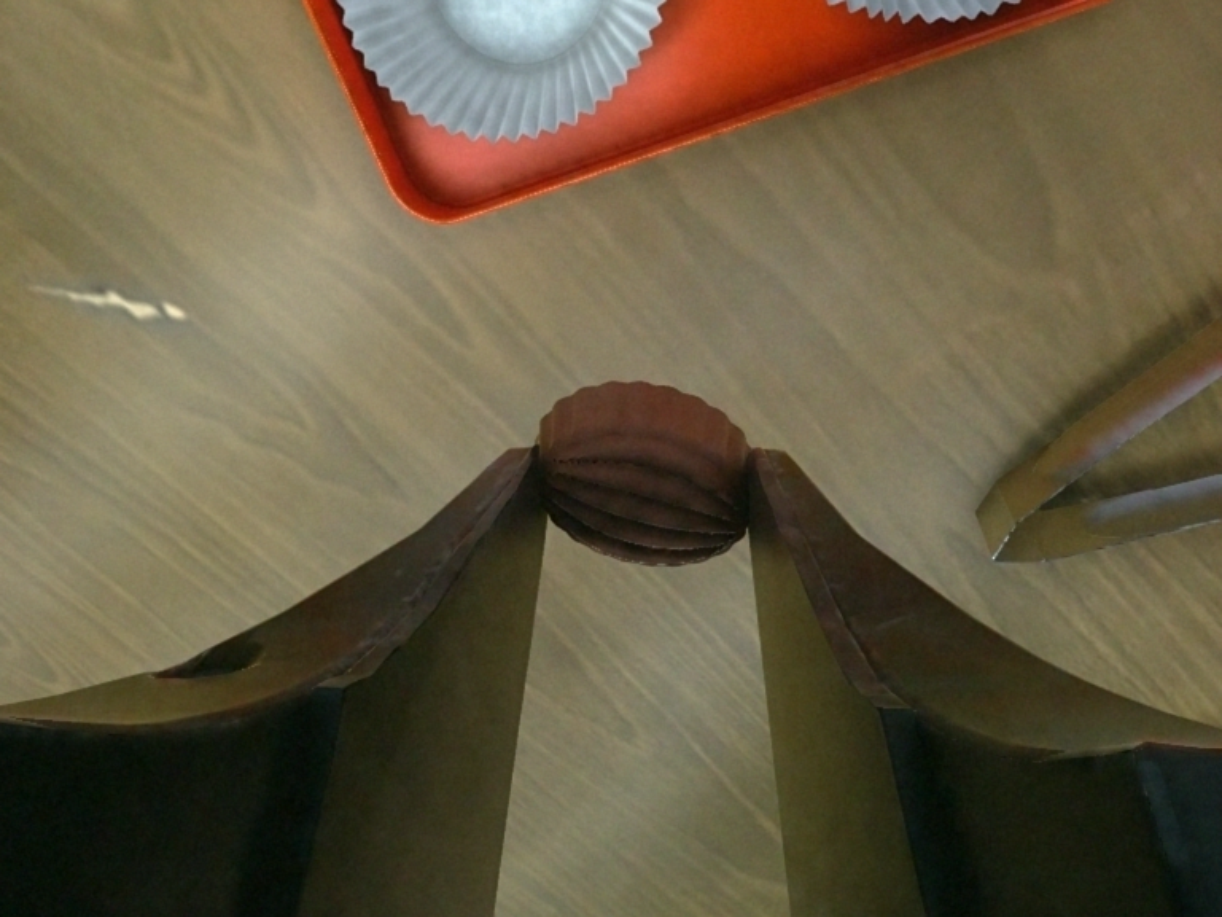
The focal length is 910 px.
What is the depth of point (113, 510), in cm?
32.5
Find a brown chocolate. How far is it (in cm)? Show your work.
Location: (635, 495)
Edge pixels: (539, 469), (747, 478)
Size in pixels = sqrt((747 - 539)^2 + (478 - 469)^2) = 208 px
True size ≈ 3.2 cm
Distance = focal length * true size / size in pixels = 910 * 3.2 / 208 = 14.0 cm
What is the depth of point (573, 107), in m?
0.22
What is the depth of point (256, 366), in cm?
29.0
